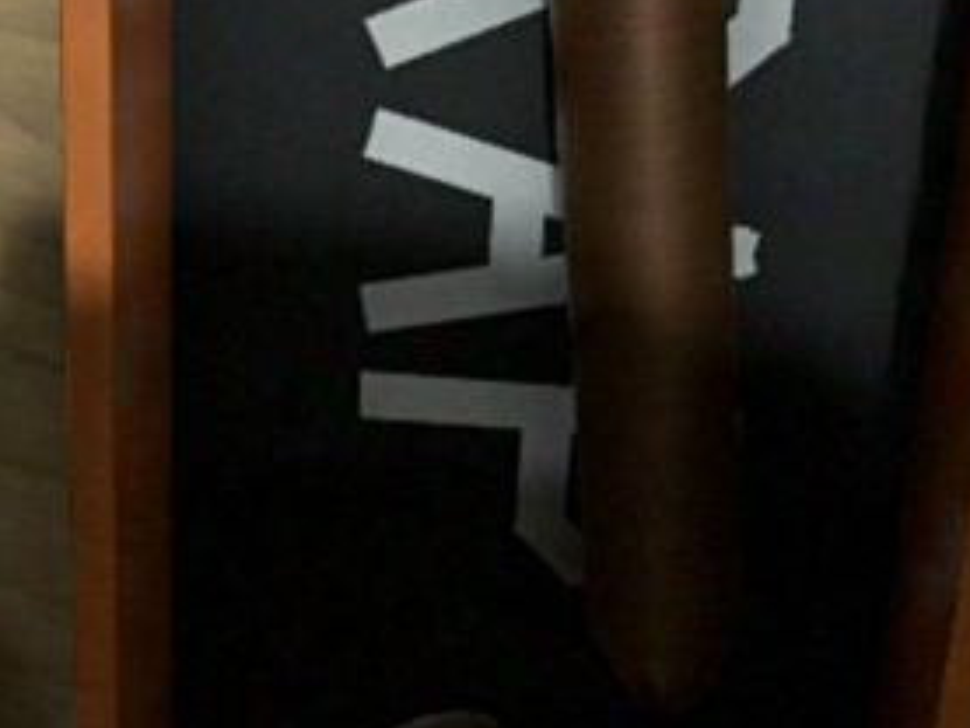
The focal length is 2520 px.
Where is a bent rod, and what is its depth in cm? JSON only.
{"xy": [632, 12], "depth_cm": 16.4}
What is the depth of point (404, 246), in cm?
18.3
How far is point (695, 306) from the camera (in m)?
0.175
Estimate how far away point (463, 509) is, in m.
0.194
